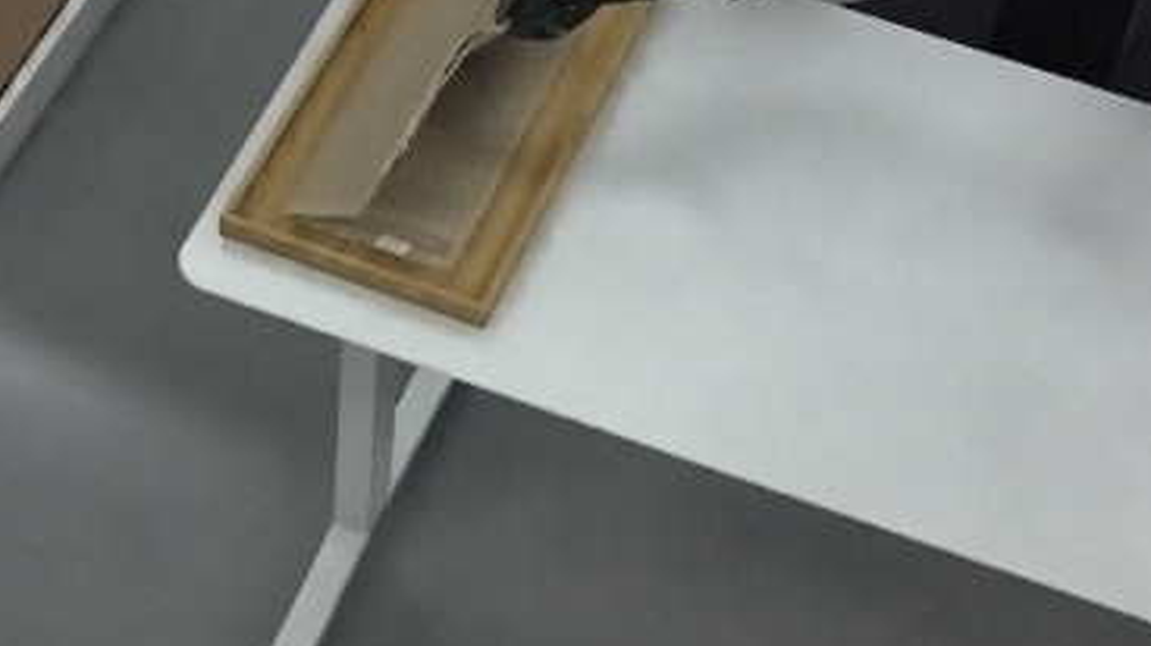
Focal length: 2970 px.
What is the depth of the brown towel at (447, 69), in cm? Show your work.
Actual size ≈ 17.1 cm
Edge pixels: (385, 32), (532, 120)
Size in pixels = √((532 - 385)² + (120 - 32)²) = 171 px
Distance = focal length × actual size / size in pixels = 2970 × 17.1 / 171 = 297.0 cm
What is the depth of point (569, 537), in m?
3.463
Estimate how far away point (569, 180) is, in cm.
276.2
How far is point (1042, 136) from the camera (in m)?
2.839
